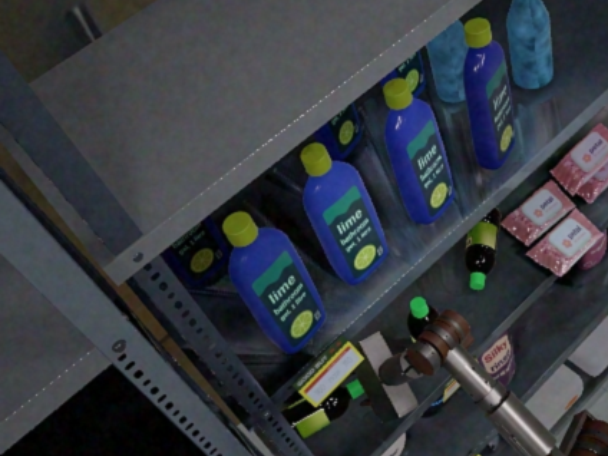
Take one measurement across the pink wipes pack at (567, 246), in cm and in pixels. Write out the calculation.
Actual size: about 8.3 cm
Edges: (551, 231), (579, 258)
Apparent size = sqrt((579 - 551)^2 + (258 - 231)^2) = 39 px
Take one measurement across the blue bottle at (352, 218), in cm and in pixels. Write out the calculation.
Actual size: about 9.5 cm
Edges: (316, 236), (373, 209)
Apparent size = sqrt((373 - 316)^2 + (236 - 209)^2) = 63 px
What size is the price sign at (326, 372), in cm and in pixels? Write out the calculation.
Actual size: about 10.0 cm
Edges: (304, 395), (352, 347)
Apparent size = sqrt((352 - 304)^2 + (395 - 347)^2) = 68 px
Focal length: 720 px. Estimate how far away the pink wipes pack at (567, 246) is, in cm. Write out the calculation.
Distance from the camera = focal length * actual size / apparent size = 720 * 8.3 / 39 = 153.2 cm
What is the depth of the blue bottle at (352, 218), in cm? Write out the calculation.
Distance from the camera = focal length * actual size / apparent size = 720 * 9.5 / 63 = 108.6 cm
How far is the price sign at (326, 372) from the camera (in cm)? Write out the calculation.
Distance from the camera = focal length * actual size / apparent size = 720 * 10.0 / 68 = 105.9 cm
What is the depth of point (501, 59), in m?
1.08
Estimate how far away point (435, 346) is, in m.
1.11
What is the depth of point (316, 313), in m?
1.05
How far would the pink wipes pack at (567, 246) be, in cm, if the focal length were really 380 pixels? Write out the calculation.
Distance from the camera = focal length * actual size / apparent size = 380 * 8.3 / 39 = 80.9 cm
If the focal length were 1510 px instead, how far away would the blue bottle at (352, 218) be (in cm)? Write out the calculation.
Distance from the camera = focal length * actual size / apparent size = 1510 * 9.5 / 63 = 227.7 cm
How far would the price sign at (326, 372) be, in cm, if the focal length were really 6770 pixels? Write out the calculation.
Distance from the camera = focal length * actual size / apparent size = 6770 * 10.0 / 68 = 995.6 cm
